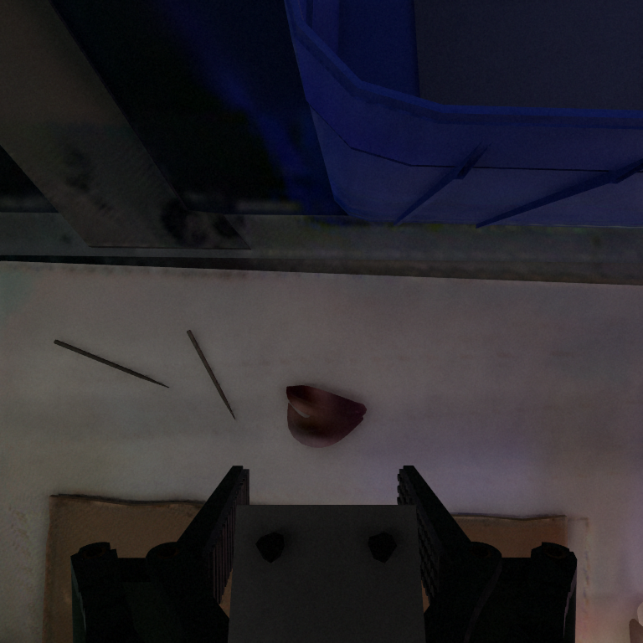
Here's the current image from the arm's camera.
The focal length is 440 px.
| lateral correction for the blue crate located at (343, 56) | right |
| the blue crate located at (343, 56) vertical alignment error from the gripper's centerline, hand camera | 240 mm up |
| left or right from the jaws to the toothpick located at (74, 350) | left |
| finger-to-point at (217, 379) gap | 106 mm |
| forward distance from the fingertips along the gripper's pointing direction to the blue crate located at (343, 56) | 88 mm |
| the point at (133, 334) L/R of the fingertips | left |
